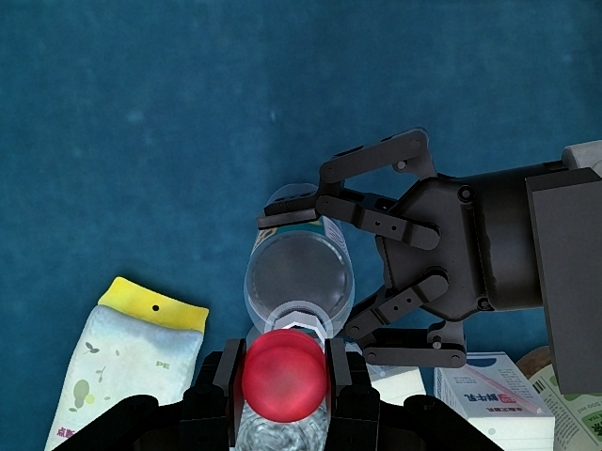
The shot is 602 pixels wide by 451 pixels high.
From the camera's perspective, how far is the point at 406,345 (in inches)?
12.74

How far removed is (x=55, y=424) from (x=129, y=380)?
81mm

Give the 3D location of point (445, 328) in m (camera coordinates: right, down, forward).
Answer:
(0.083, 0.059, 0.319)

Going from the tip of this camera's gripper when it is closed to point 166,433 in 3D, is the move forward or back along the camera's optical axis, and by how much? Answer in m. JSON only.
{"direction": "back", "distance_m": 0.047}

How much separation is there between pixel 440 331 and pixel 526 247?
8.1cm

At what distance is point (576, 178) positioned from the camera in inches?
8.54

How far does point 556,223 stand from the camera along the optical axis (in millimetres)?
215

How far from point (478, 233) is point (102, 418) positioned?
191 mm

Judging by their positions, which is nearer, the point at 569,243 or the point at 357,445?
the point at 357,445

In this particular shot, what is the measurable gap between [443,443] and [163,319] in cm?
36.7

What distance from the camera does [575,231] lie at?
21.5 centimetres

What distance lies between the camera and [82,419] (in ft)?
1.521

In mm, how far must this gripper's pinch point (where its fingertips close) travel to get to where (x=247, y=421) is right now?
175

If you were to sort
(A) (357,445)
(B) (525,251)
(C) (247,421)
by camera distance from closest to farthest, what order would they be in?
(A) (357,445) → (B) (525,251) → (C) (247,421)

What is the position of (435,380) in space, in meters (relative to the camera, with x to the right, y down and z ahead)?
(0.119, 0.136, 0.491)

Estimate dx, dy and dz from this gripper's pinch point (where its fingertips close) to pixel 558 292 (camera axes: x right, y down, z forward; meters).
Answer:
(0.109, -0.026, 0.019)

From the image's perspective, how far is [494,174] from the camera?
0.946 ft

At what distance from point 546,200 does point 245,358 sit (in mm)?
129

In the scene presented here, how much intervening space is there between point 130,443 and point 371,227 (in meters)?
0.182

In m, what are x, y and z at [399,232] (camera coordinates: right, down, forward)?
(0.052, 0.004, 0.296)

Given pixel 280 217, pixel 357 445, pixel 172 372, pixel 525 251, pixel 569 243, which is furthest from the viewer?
pixel 172 372

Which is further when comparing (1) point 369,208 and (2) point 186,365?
(2) point 186,365

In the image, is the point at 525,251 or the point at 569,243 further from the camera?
the point at 525,251

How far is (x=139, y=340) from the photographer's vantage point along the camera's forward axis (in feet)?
1.509

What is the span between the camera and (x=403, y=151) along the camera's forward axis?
0.287m

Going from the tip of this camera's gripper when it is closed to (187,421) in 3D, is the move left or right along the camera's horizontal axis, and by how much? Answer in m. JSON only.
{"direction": "left", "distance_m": 0.023}

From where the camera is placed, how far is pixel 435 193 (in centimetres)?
29.1
